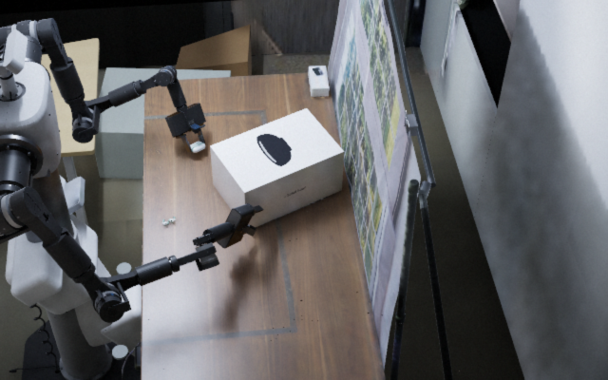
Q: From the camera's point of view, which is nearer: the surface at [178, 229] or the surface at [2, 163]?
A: The nearer one is the surface at [2, 163].
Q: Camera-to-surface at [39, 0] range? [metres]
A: It's 1.65 meters away.
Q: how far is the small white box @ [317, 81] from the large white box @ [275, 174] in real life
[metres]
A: Somewhere around 0.70 meters.
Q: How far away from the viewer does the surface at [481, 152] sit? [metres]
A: Close to 4.37 meters.
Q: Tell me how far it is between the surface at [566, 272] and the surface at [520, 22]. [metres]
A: It's about 0.97 meters.
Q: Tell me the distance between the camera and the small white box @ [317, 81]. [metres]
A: 3.84 meters or so.
